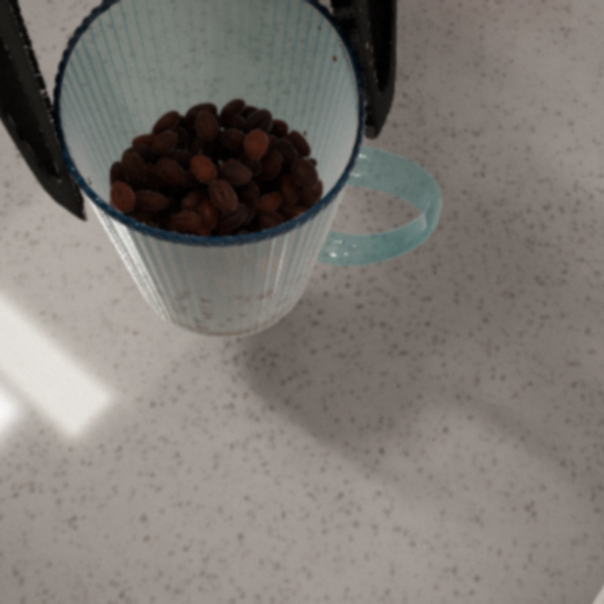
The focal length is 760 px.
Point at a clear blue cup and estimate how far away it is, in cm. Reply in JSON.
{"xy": [230, 296], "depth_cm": 23.6}
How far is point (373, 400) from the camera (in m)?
0.371
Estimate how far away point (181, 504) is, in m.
0.351
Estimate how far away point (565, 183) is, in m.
0.413
